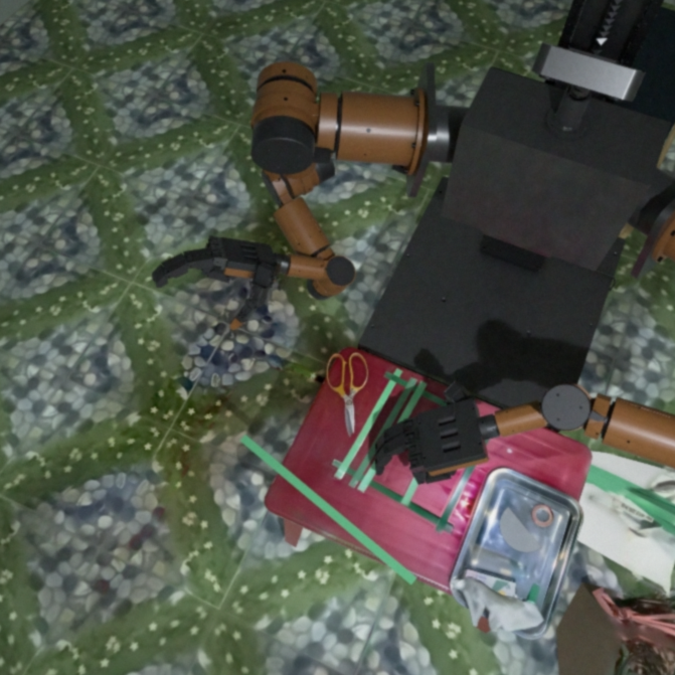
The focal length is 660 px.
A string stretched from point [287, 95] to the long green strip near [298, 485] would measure 0.80 metres.
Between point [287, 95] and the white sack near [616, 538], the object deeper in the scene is the white sack near [616, 538].
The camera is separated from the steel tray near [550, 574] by 1.35 metres.
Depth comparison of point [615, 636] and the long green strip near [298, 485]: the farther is point [615, 636].
